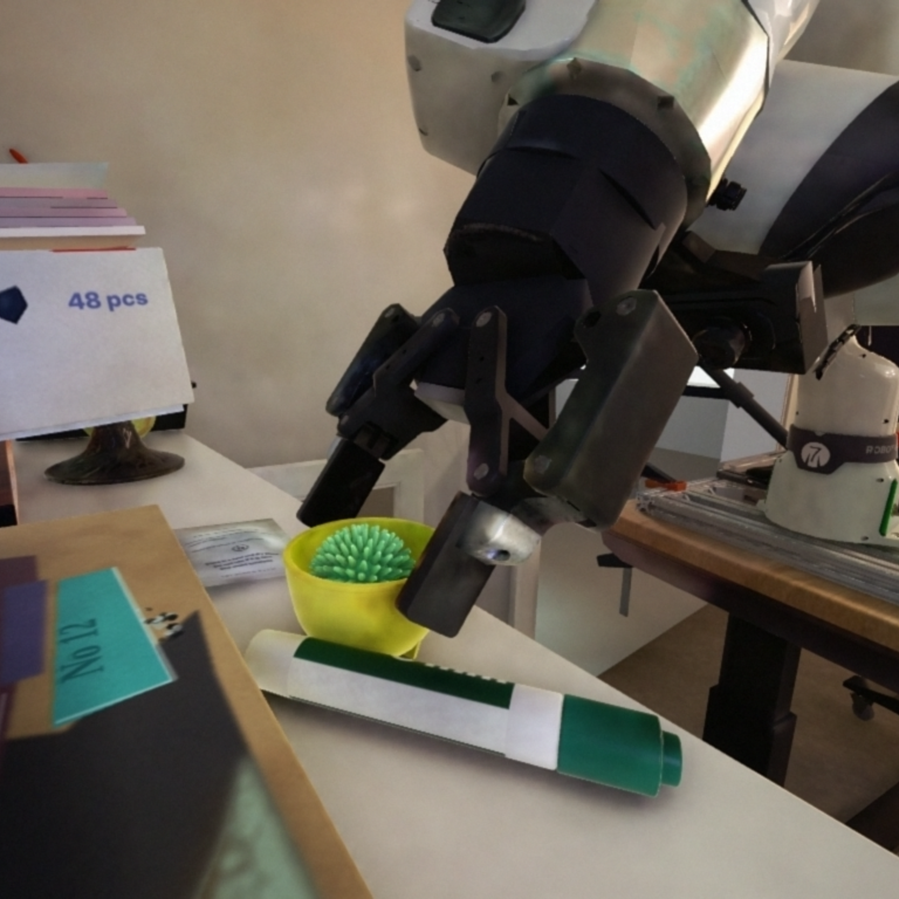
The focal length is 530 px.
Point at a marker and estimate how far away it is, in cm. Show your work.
Position in the image: (313, 674)
Endpoints: (244, 653), (559, 732)
Span in pixels = sqrt((559 - 244)^2 + (732 - 653)^2) = 325 px
Physical span: about 9.1 cm
Depth = focal length * physical span / span in pixels = 530 * 9.1 / 325 = 14.8 cm
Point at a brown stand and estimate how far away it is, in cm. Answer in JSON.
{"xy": [102, 459], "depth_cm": 38.2}
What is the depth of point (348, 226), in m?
0.933
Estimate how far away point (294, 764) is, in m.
0.069
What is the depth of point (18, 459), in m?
0.428
